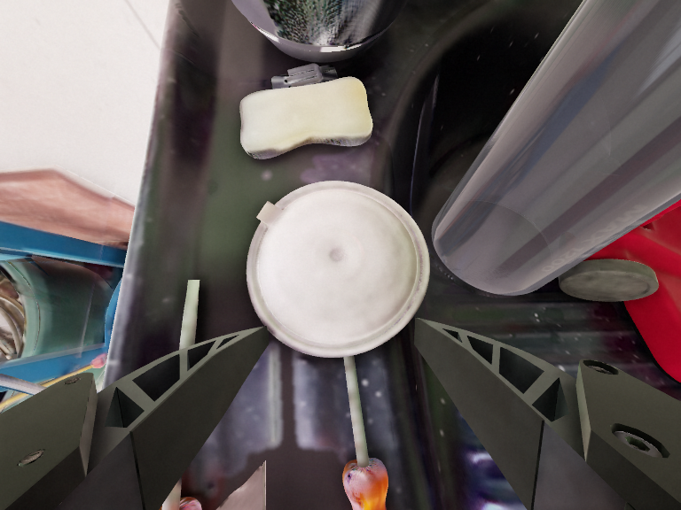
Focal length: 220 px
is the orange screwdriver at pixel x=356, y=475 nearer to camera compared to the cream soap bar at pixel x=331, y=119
Yes.
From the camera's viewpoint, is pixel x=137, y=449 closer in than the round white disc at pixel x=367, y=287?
Yes.
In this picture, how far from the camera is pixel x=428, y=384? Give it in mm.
About 169 millimeters.
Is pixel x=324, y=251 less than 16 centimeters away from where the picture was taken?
Yes.
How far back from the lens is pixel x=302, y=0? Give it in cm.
About 11.1 centimeters.
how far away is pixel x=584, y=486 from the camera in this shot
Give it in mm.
42 millimeters.
